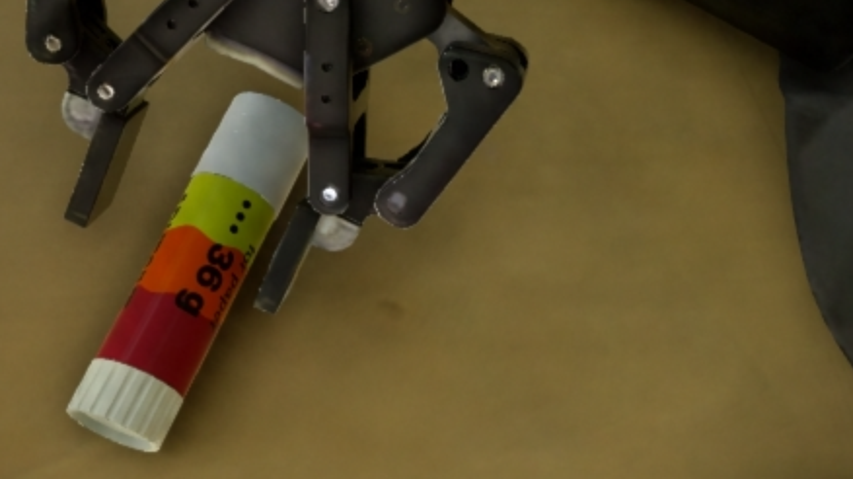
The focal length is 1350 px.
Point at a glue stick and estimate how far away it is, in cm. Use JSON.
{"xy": [139, 384], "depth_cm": 38.5}
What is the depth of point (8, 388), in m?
0.403
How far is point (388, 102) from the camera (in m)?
0.470
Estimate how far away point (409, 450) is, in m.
0.429
